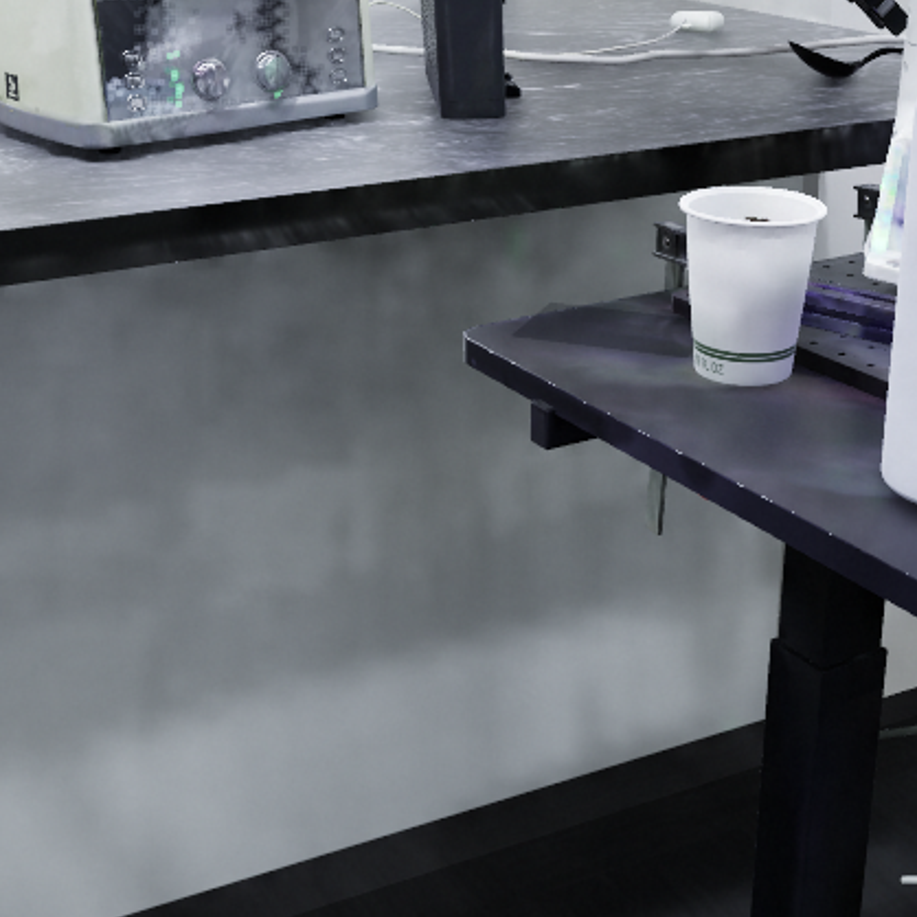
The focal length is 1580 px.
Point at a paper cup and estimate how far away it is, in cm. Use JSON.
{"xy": [762, 332], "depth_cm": 97.1}
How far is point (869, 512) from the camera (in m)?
0.82
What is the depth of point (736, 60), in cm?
163.2
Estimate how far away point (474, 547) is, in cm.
193.1
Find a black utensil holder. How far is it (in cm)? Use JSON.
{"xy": [459, 77], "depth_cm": 134.6}
